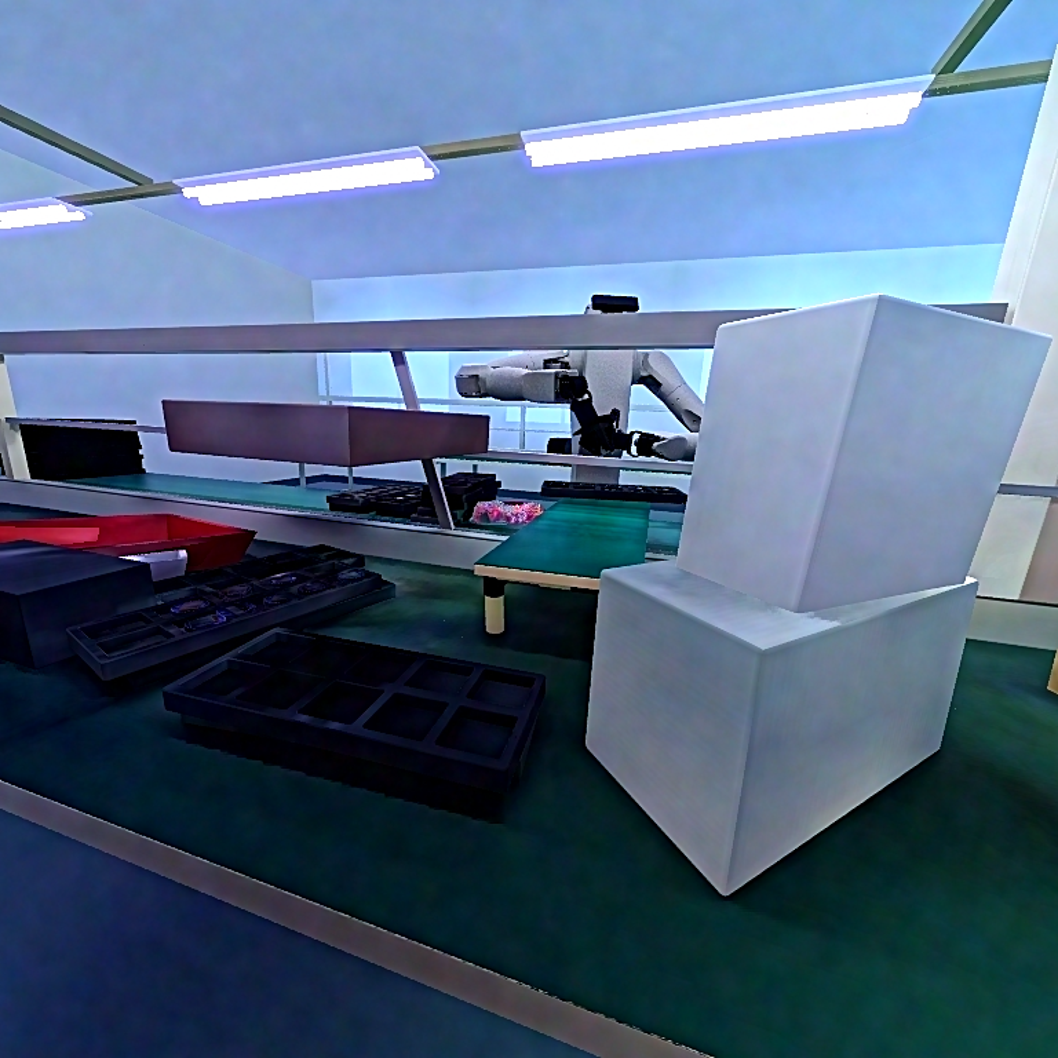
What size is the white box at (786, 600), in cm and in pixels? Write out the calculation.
True size ≈ 42.6 cm
Endpoints: (709, 881), (871, 294)
Apparent size = √((871 - 709)² + (881 - 294)²) = 609 px
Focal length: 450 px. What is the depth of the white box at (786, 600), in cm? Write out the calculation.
Depth = focal length · true size / apparent size = 450 · 42.6 / 609 = 31.5 cm
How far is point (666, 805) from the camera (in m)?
0.369
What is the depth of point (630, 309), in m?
1.649
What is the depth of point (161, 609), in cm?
65.2
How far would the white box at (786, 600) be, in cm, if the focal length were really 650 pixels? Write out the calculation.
Depth = focal length · true size / apparent size = 650 · 42.6 / 609 = 45.5 cm
